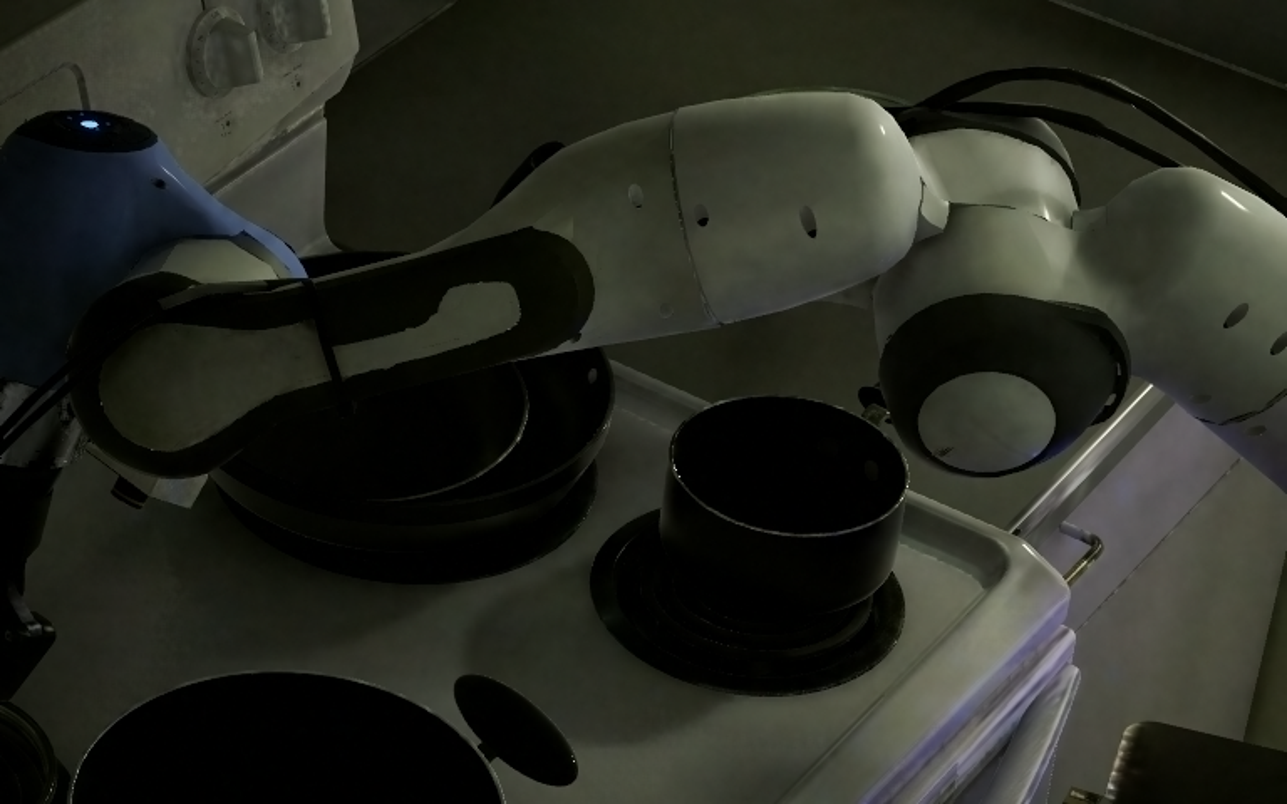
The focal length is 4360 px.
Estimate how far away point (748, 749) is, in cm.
249.4
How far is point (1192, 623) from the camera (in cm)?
320.2
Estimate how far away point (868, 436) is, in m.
2.637
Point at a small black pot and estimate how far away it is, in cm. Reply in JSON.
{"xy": [785, 506], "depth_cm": 266.1}
